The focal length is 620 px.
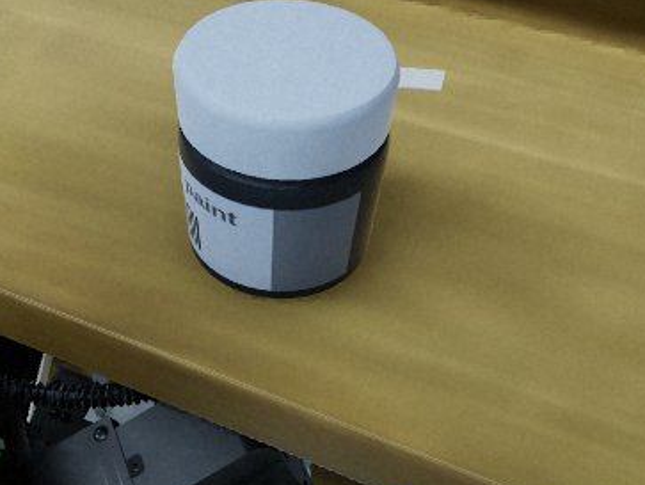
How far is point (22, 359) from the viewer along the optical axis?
513 mm

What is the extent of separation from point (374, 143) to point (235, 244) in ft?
0.122

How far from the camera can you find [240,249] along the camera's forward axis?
141 millimetres

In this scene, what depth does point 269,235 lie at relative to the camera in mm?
136

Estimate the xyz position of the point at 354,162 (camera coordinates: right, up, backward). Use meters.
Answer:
(0.006, 0.015, -0.130)

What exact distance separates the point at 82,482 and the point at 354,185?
154 millimetres

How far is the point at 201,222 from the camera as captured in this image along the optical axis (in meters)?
0.144

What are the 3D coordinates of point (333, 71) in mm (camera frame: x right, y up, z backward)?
(2, 32, -128)

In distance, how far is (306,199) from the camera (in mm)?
130

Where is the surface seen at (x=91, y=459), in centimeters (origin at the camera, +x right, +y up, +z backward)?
(-8.5, -7.9, -21.3)

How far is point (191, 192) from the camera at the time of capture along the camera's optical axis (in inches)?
5.56

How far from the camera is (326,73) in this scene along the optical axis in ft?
0.420

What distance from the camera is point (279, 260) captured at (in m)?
0.141

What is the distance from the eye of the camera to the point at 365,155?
0.431 feet
